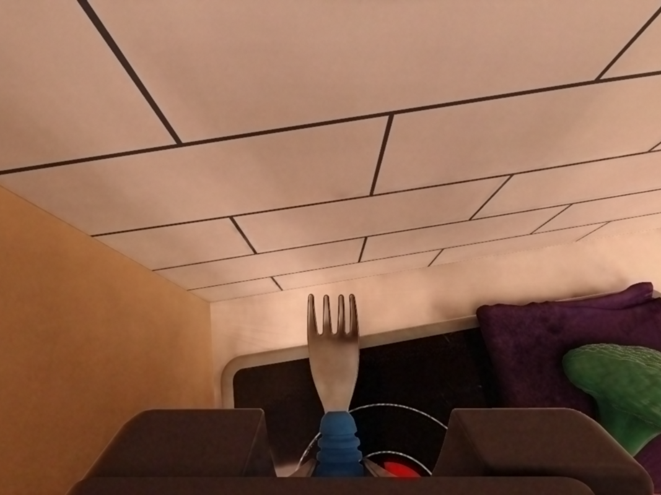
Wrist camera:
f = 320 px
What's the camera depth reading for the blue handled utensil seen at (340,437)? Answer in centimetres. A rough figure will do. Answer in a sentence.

From where the picture was taken, the blue handled utensil seen at (340,437) is about 13 cm away.

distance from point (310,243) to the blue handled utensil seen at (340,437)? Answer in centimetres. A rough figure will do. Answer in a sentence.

distance from point (310,243) to the blue handled utensil seen at (340,437) is roughly 8 cm

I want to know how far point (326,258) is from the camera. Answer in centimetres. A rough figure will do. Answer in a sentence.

The distance from the camera to point (326,258) is 17 cm.

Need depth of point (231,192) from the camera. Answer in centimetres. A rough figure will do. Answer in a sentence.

From the viewpoint of this photo, point (231,192) is 10 cm away.

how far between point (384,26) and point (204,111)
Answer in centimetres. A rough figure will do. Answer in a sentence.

The distance separating point (384,26) and point (204,111) is roughly 4 cm.

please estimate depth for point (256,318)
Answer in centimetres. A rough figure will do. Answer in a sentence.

In this image, the depth of point (256,318) is roughly 21 cm.

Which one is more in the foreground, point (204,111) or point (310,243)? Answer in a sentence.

Of point (204,111) and point (310,243), the lower depth value goes to point (204,111).

